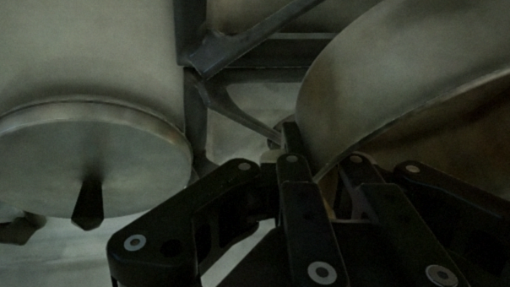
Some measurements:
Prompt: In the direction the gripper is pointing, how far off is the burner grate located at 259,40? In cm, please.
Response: 3.2 cm.

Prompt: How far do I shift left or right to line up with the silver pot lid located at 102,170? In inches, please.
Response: Left: 5.4 in.

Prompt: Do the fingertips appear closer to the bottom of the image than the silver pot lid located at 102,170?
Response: No.

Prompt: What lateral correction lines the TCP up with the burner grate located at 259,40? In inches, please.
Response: Left: 0.9 in.

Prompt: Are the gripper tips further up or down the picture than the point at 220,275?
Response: Up.

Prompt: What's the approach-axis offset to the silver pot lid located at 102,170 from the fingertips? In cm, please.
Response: 6.2 cm.

